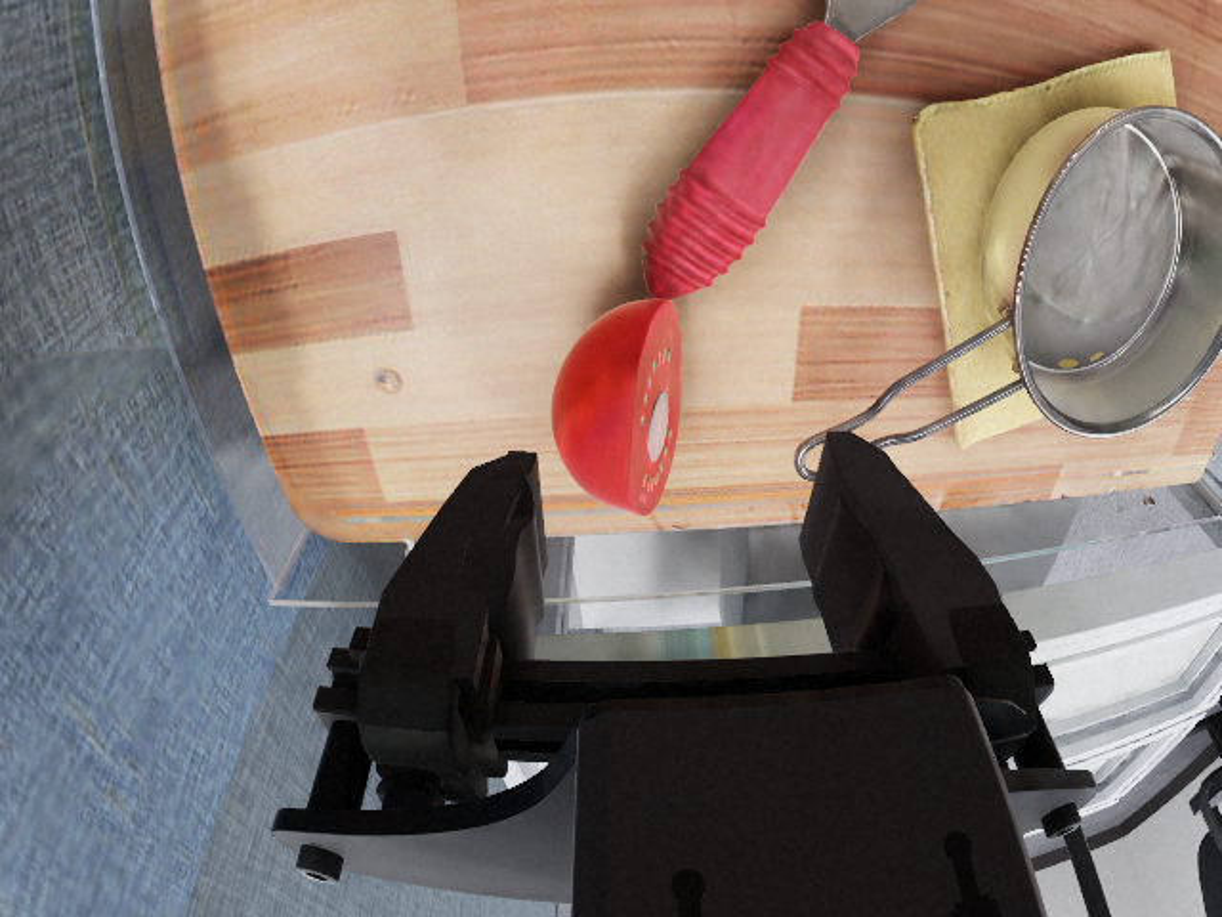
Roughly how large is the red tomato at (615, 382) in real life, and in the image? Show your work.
True size ≈ 4.6 cm
Edges: (615, 308), (615, 507)
Apparent size = 507 − 308 = 199 px
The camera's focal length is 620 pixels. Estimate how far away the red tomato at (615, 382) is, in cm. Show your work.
Depth = focal length × true size / apparent size = 620 × 4.6 / 199 = 14.3 cm
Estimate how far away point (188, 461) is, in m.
0.225
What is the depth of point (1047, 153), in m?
0.114
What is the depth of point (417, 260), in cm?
15.7
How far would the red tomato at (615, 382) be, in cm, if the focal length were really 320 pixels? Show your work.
Depth = focal length × true size / apparent size = 320 × 4.6 / 199 = 7.4 cm
